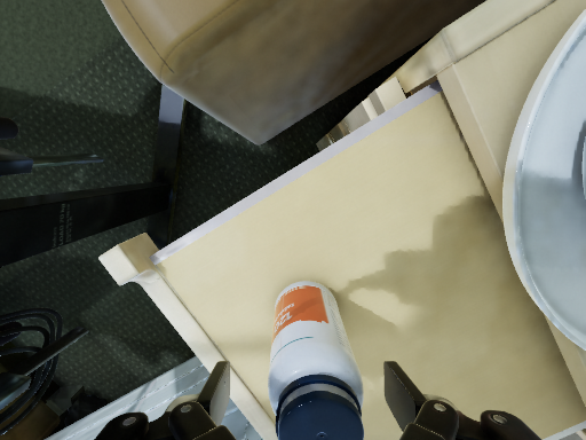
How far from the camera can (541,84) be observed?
13.1 centimetres

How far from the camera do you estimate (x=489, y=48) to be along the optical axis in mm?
144

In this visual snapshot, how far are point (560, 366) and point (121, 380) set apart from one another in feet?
4.344

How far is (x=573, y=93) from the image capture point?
140 millimetres

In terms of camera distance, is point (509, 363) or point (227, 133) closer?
point (509, 363)

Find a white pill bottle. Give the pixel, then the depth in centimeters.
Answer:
(315, 340), 13.9 centimeters

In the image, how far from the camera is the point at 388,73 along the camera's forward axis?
2.702ft

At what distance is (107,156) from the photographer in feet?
2.809

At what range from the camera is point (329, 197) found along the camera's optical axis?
198mm

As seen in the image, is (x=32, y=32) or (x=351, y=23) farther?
(x=32, y=32)

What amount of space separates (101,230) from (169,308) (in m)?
0.436

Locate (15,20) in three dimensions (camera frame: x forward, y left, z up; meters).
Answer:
(0.794, 0.848, 0.610)

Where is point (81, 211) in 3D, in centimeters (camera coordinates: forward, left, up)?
(47.3, 38.4, 1.6)

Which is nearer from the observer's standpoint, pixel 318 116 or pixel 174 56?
pixel 174 56

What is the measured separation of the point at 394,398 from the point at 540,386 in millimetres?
212

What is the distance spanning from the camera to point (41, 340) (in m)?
0.999

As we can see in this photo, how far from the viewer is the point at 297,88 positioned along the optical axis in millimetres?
421

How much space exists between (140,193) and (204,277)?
21.46 inches
